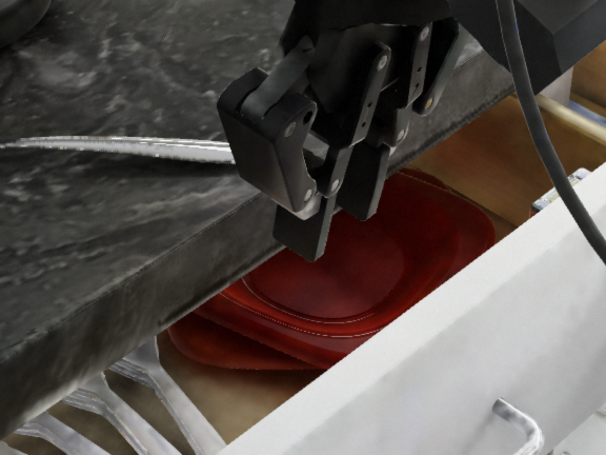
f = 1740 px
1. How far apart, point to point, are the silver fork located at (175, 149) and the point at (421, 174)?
10.1 inches
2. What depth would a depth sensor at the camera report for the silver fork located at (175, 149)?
29.3 inches
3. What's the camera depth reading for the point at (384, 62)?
24.4 inches
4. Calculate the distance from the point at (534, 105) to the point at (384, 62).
9.2 inches
